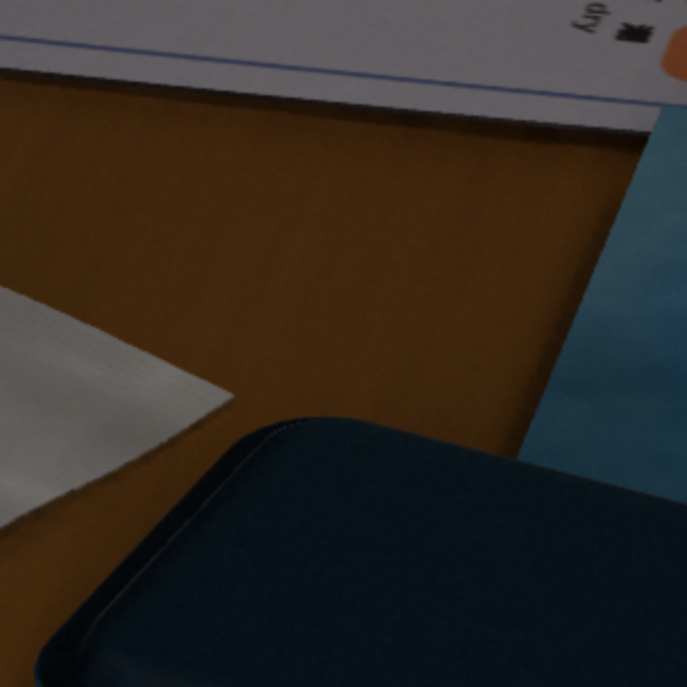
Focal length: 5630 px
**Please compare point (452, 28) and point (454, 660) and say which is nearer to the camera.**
Point (454, 660).

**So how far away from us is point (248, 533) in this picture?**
582 millimetres.

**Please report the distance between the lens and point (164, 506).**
626 millimetres.

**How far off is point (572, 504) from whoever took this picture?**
588 millimetres.

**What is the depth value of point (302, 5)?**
724 millimetres.

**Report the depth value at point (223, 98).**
708 millimetres.

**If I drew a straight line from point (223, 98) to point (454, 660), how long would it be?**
160 millimetres.

